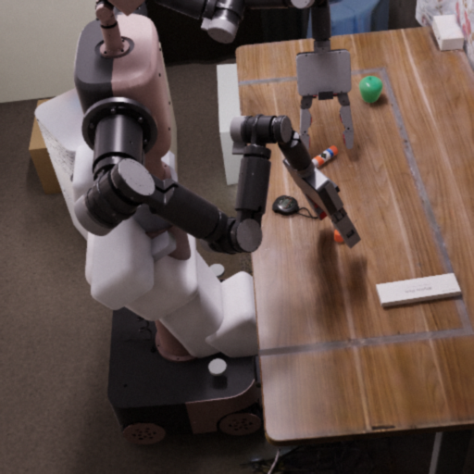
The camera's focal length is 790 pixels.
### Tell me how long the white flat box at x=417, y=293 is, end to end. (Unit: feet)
0.6 feet

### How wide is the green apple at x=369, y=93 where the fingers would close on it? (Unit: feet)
0.2 feet

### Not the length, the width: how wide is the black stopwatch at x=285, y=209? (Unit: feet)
0.2 feet

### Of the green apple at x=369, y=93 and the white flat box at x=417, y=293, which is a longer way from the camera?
the green apple

